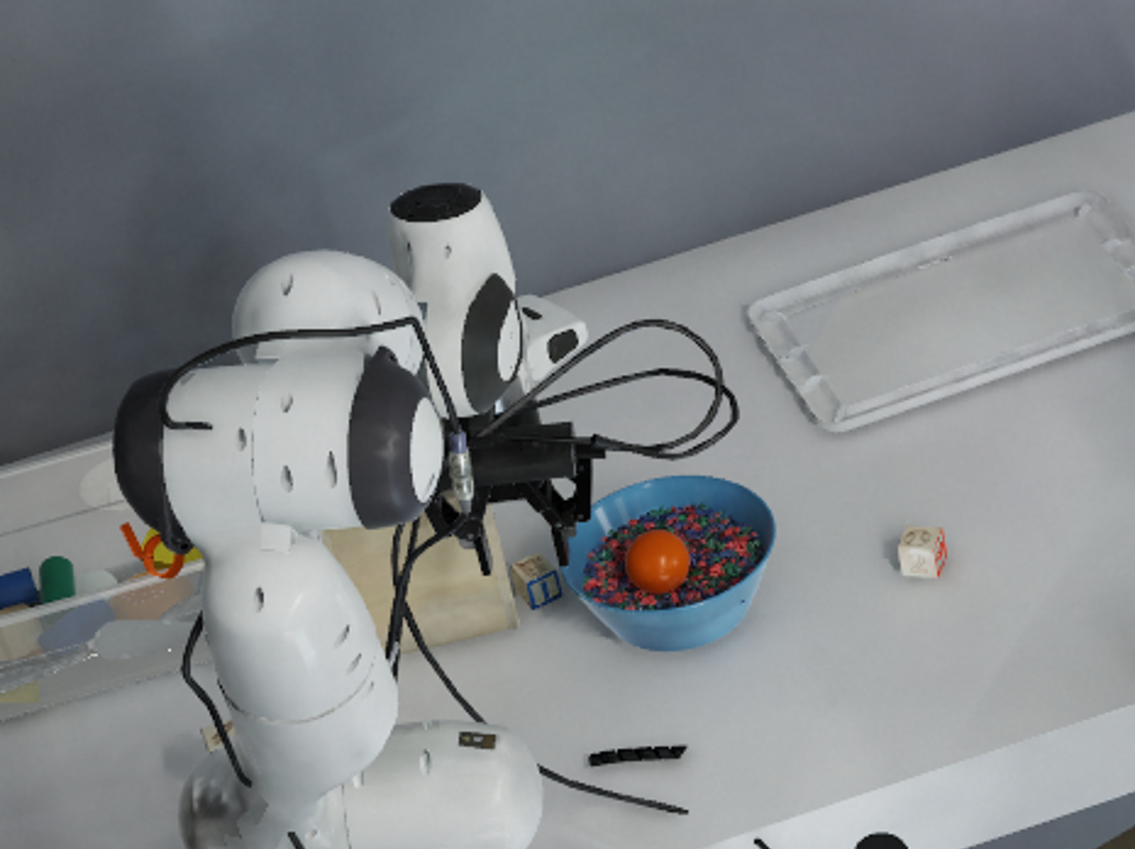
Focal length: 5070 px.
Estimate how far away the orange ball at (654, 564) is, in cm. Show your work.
Actual size ≈ 5.1 cm
Endpoints: (634, 585), (680, 539)
Apparent size = sqrt((680 - 634)^2 + (585 - 539)^2) = 65 px
Distance = focal length * actual size / apparent size = 5070 * 5.1 / 65 = 397.8 cm
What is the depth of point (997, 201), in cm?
447.2
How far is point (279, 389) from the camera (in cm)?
329.7
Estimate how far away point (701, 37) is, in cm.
436.2
